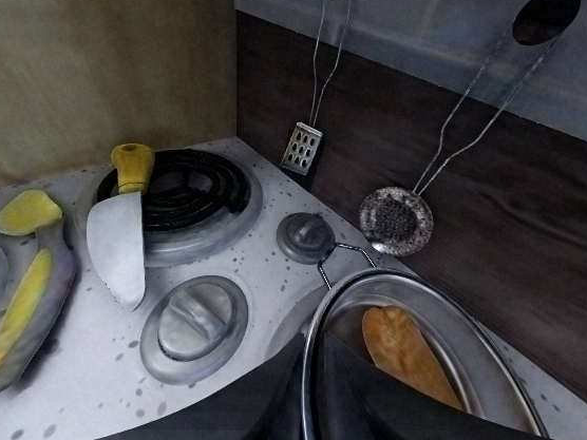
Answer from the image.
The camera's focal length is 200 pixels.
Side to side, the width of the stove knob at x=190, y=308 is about 1.4 in.
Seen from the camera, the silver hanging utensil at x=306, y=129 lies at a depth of 7.0 in.
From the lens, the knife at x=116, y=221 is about 4.9 in away.
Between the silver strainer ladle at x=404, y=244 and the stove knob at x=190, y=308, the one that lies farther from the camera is the silver strainer ladle.
